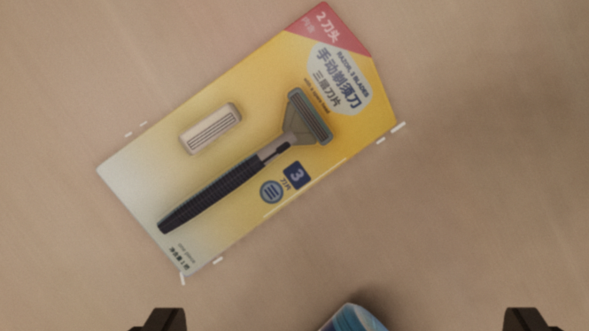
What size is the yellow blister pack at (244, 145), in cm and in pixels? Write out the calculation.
Actual size ≈ 18.8 cm
Opposite edges: (140, 225), (369, 52)
Apparent size = √((369 - 140)² + (225 - 52)²) = 287 px
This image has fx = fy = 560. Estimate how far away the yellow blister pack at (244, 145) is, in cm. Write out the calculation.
Distance = focal length × actual size / apparent size = 560 × 18.8 / 287 = 36.7 cm
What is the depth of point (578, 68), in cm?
37.7
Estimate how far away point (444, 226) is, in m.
0.396
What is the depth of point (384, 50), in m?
0.364
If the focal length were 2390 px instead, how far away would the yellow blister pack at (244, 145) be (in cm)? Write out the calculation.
Distance = focal length × actual size / apparent size = 2390 × 18.8 / 287 = 156.6 cm
